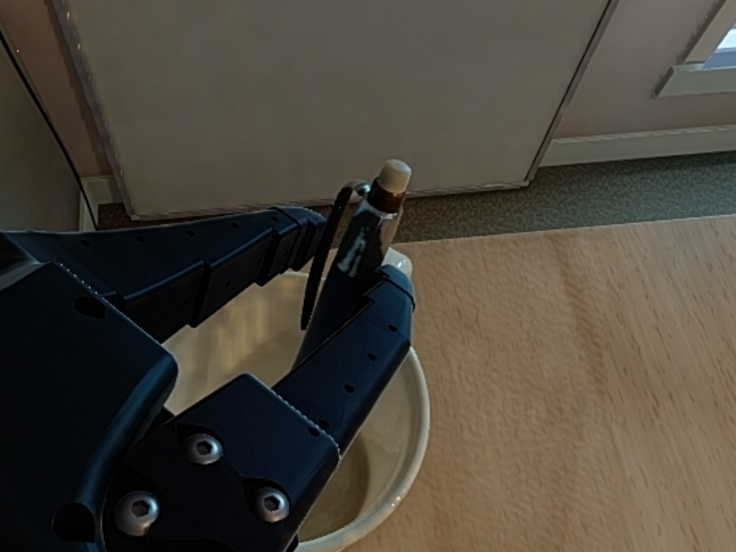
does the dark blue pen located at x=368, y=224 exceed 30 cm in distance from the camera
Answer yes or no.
no

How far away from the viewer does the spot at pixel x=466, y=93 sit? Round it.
about 119 cm

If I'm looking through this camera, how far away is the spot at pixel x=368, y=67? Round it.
about 110 cm

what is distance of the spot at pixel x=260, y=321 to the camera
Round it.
about 20 cm

